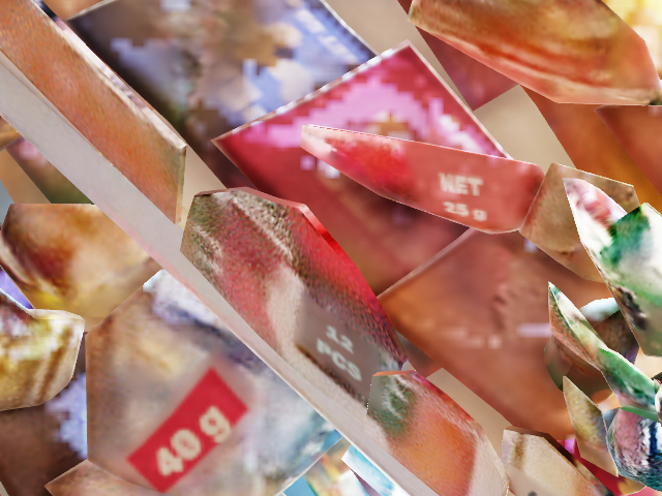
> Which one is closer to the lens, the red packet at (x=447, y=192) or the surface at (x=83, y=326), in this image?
red packet at (x=447, y=192)
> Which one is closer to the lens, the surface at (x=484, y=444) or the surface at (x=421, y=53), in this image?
surface at (x=484, y=444)
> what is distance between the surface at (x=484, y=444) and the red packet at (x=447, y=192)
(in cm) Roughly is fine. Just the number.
12
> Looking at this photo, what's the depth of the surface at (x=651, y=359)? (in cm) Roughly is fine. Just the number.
106
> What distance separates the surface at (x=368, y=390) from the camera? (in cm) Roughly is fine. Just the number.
104
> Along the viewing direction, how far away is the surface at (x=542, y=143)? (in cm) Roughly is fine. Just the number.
117
